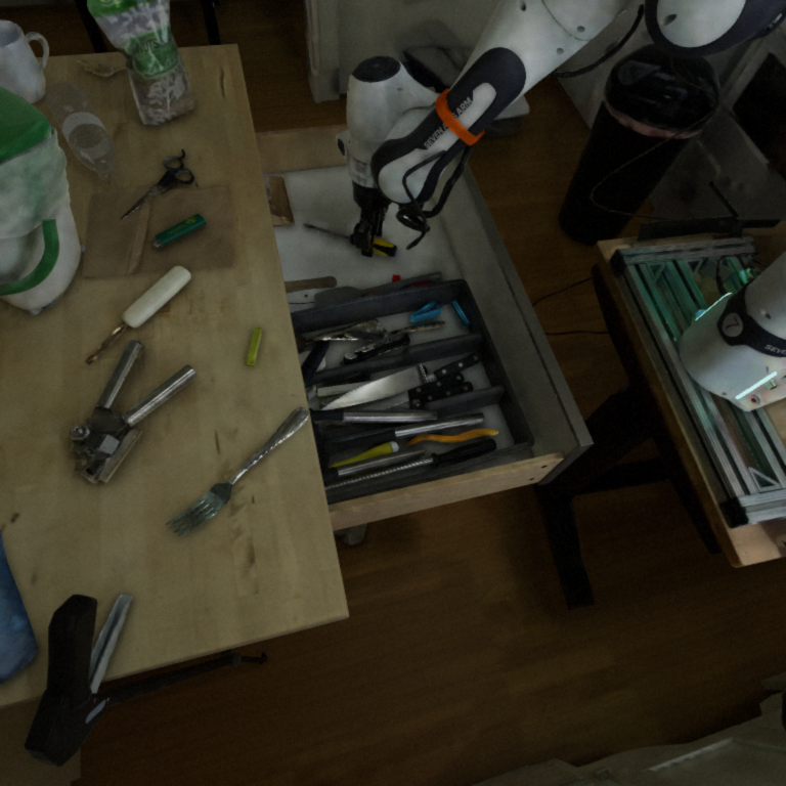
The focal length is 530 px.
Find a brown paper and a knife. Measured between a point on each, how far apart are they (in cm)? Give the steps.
Brown paper: pixel (131, 242), depth ≈ 78.4 cm
Knife: pixel (404, 378), depth ≈ 90.7 cm
Gap in the image plane ≈ 45.5 cm
Depth gap = 90.7 - 78.4 = 12.3 cm
Distance = sqrt(gap in the image plane^2 + depth gap^2) = sqrt(45.5^2 + 12.3^2) = 47.1 cm
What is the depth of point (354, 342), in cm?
95.1
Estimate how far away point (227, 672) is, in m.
1.320
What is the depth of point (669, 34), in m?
0.481
